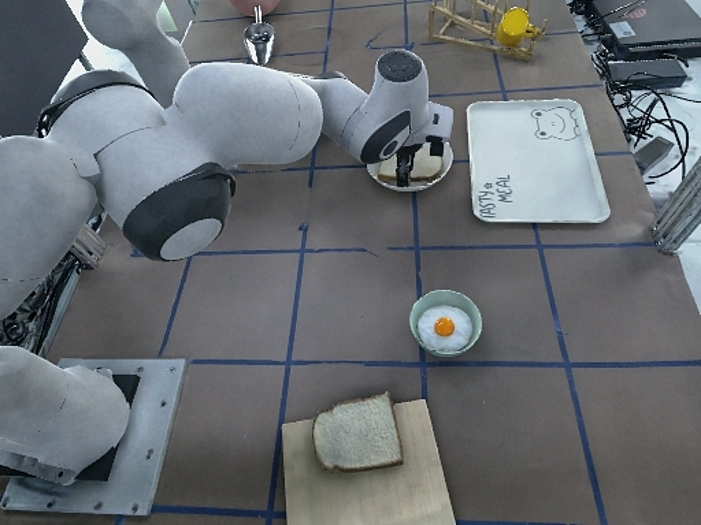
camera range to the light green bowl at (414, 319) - 782mm
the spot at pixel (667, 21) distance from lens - 1275mm
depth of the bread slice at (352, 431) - 697mm
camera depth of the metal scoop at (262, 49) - 1369mm
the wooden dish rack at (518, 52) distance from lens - 1205mm
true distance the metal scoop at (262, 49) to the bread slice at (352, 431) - 1172mm
